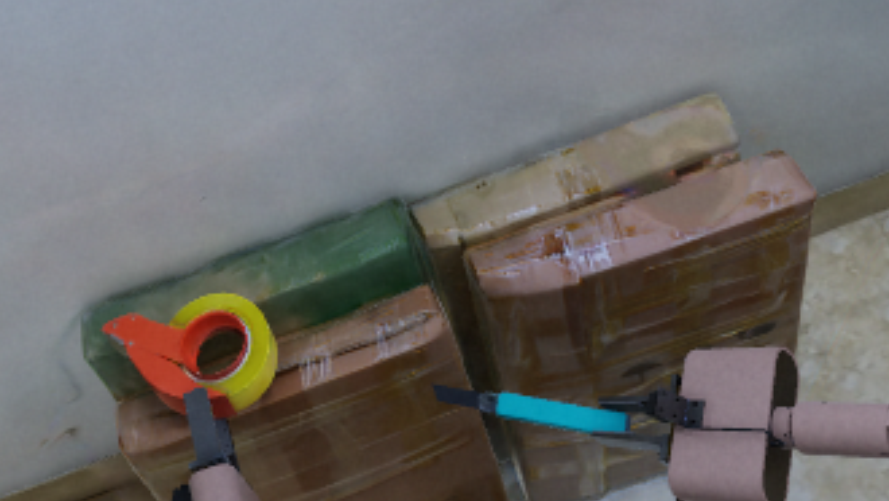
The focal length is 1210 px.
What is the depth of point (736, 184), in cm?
144.7
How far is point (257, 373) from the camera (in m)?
1.342
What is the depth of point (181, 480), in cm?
147.3
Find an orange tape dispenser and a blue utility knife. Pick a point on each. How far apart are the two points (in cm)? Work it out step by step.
Orange tape dispenser: at (152, 340), depth ≈ 137.6 cm
Blue utility knife: at (526, 413), depth ≈ 126.7 cm
Gap across the image ≈ 41.2 cm
Depth gap = 137.6 - 126.7 = 10.9 cm
Total distance = sqrt(gap across the image^2 + depth gap^2) = sqrt(41.2^2 + 10.9^2) = 42.6 cm
